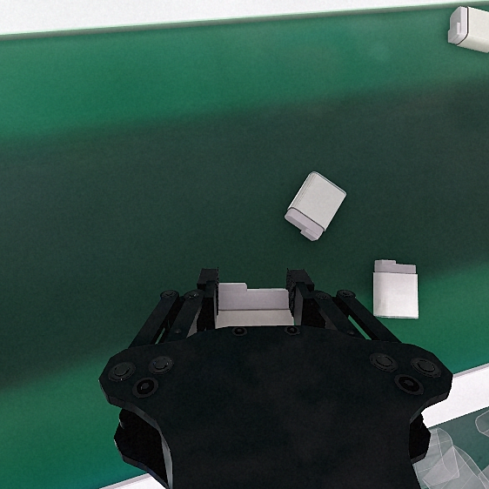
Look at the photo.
Query: How do I reposition the tool tip sideways and up or down so it's aimed at the rounded rectangular block at (320,210)? In m, please. Digits only. Count left and up as positive.
Result: [-0.074, 0.006]
Query: How far must the end effector travel sideways and vertically to aim directly at the white component at (483,29)? In m, please. Digits only. Use signs: + is left and up.
Result: [-0.277, 0.184]
Query: If we only count the gripper's forward direction, how far is the rounded rectangular block at (320,210) from the fingertips? In m, please. Digits only.
Result: 0.130
Query: If we only count the gripper's forward direction, how far is the white component at (483,29) from the fingertips? In m, please. Digits only.
Result: 0.258
